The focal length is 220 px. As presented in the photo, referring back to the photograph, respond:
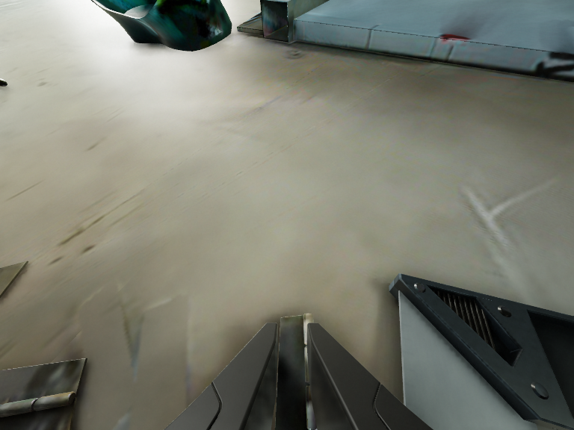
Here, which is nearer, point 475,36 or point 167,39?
point 475,36

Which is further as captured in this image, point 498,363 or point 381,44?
point 381,44

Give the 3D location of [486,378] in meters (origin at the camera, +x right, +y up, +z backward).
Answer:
(0.069, -0.057, -0.077)

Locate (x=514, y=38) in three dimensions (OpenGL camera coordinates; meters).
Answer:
(0.242, 0.188, -0.238)

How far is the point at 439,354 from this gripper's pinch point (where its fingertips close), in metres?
0.056

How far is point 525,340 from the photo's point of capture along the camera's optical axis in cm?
8.1

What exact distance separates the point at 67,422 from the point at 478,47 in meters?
0.411

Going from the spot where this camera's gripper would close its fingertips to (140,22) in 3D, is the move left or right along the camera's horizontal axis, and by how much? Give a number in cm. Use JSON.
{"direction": "left", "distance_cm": 18.7}

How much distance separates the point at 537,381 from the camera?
2.86 inches

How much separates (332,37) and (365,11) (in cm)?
7.5

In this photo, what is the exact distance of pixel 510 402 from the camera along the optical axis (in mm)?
73

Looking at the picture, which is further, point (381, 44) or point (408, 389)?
point (381, 44)

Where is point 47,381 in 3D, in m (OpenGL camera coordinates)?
(-0.096, -0.067, -0.089)

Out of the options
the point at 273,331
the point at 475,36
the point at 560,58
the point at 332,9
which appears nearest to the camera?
the point at 273,331

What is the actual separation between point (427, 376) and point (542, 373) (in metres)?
0.036

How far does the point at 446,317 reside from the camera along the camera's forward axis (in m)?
0.086

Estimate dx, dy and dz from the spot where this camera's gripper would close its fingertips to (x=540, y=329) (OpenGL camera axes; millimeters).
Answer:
(99, 0, -6)

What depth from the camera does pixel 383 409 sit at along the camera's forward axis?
0.135 ft

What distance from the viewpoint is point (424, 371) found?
0.080 metres

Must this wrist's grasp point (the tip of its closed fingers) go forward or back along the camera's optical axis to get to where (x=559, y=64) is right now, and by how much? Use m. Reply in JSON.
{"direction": "forward", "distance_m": 0.137}

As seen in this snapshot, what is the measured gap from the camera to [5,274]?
0.117 m

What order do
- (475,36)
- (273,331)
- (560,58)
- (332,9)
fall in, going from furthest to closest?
(332,9) → (475,36) → (560,58) → (273,331)

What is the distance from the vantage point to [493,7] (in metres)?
0.307

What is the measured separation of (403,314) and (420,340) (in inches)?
0.40

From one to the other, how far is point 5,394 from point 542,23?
53.7 centimetres

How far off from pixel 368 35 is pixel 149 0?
0.343 m

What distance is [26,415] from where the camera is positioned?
8.3 cm
